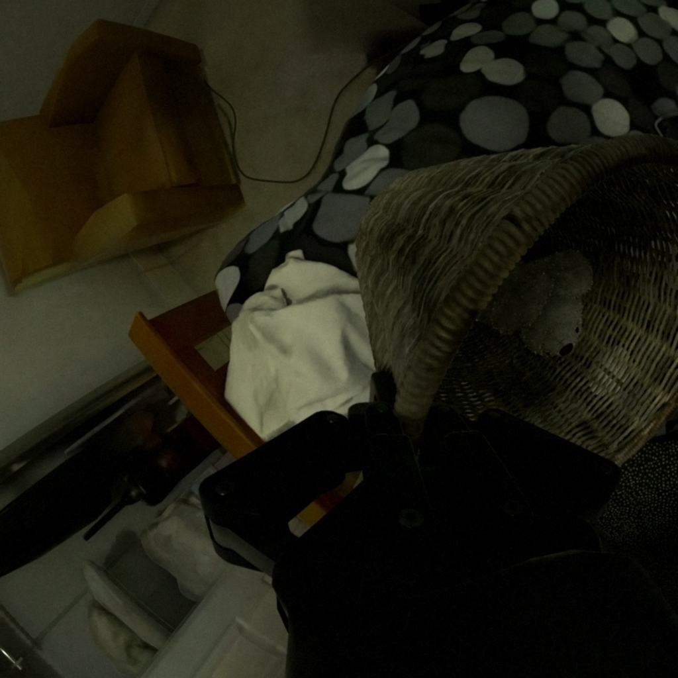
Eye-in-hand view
**Checking: how far is the woven basket at (406, 234) from my camera right now? (Unit: m) Use a full sentence.**
Along the camera's viewing axis, the woven basket at (406, 234) is 0.184 m out.

**What's the distance from my viewpoint to the spot at (94, 588)? (Unit: m) Use a full sentence.**
The z-distance from the camera to the spot at (94, 588) is 0.827 m.

**Looking at this photo, what's the depth of the spot at (567, 514)? (Unit: m) Use a full sentence.**
The estimated depth of the spot at (567, 514) from the camera is 0.070 m.

**Which object lies further away from the lens, the spot at (397, 105) or the spot at (118, 167)? Use a full sentence.**
Between the spot at (118, 167) and the spot at (397, 105), the one that lies farther from the camera is the spot at (118, 167).

**Measure the spot at (651, 558) to the woven basket at (406, 234), straight line. (Unit: m) Use a full sentence.**
The distance of the spot at (651, 558) from the woven basket at (406, 234) is about 0.705 m.

**The spot at (403, 311) to the spot at (397, 105), how far? (Unit: m) Use a full sentence.**
Going straight from the spot at (403, 311) to the spot at (397, 105) covers 0.437 m.

**Estimate how far from the lens the spot at (317, 492) is. (Unit: m) Use a full sentence.**
The camera is separated from the spot at (317, 492) by 0.112 m.

**Find the depth of the spot at (651, 558). (Unit: m) Use a full sentence.**
The camera is separated from the spot at (651, 558) by 0.343 m.

